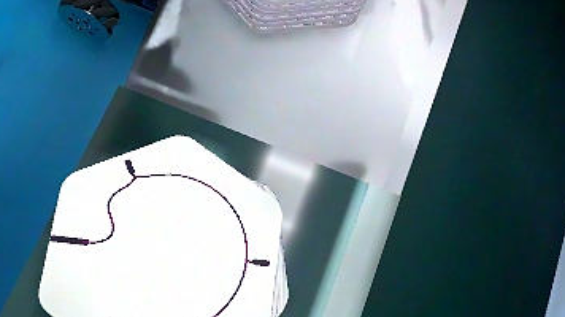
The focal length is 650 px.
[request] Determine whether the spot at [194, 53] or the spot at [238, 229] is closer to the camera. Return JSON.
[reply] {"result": "spot at [238, 229]"}
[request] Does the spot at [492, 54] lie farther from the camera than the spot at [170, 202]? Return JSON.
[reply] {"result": true}
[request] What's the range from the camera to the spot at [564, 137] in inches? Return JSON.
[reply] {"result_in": 34.2}
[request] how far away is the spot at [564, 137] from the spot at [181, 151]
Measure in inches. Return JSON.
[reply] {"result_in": 19.9}
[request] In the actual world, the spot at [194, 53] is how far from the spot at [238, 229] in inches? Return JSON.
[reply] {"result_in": 10.4}
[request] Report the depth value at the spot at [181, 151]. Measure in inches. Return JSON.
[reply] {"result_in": 28.8}
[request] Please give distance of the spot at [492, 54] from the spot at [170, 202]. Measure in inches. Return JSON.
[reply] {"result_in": 19.3}
